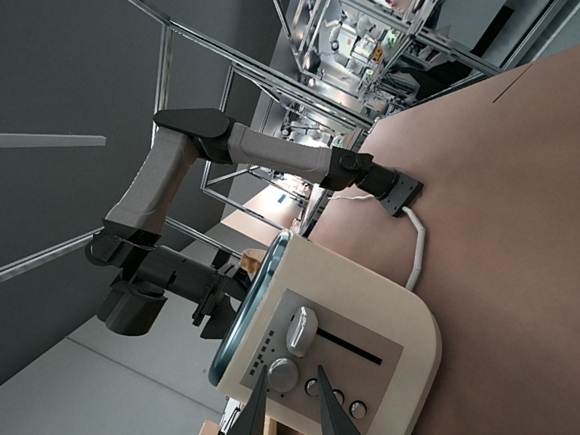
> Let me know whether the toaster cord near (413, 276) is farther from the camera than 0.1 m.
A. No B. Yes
B
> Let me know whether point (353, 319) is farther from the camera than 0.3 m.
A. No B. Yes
A
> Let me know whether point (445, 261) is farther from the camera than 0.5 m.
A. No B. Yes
A
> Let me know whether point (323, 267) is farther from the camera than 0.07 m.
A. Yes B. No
A
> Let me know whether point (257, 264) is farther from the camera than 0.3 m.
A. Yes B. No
B
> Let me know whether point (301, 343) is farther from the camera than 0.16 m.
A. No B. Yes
A
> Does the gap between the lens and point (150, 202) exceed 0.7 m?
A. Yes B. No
B
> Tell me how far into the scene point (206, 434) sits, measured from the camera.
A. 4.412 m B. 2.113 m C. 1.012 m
C
